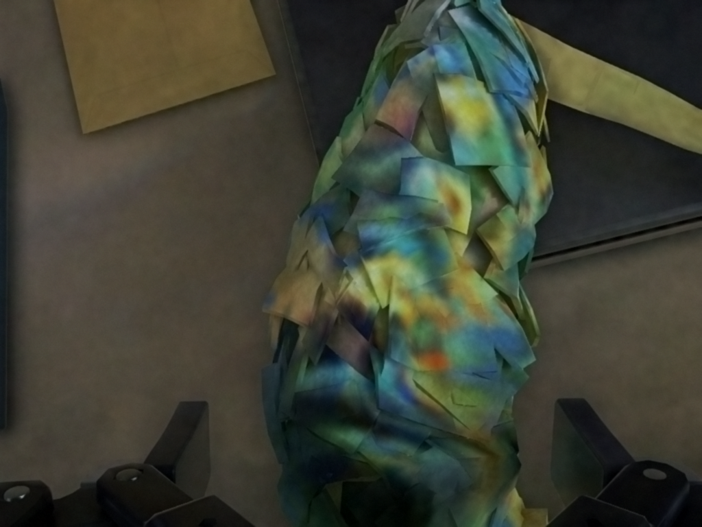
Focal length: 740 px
<question>the move, not forward, that aims the claw at the spot at pixel column 292, row 193 in cm? Answer in a sentence.</question>
<answer>Shift it 3.0 cm to the left and 5.1 cm up.</answer>
<question>Distance from the end of the fingers to the spot at pixel column 618, row 202, please. Use cm. Answer in a sentence.</question>
<answer>The fingertips are 11.2 cm from the spot at pixel column 618, row 202.</answer>
<question>How do I reposition the tool tip sideways and up or down so it's aimed at the spot at pixel column 22, row 225 in cm? Reply in plain English.</question>
<answer>13.0 cm to the left and 3.9 cm up in the end effector's frame.</answer>
<question>Robot, how far forward along the approach axis is the spot at pixel column 292, row 193 from your fingertips in cm? Tell me briefly.</question>
<answer>The spot at pixel column 292, row 193: 8.8 cm.</answer>
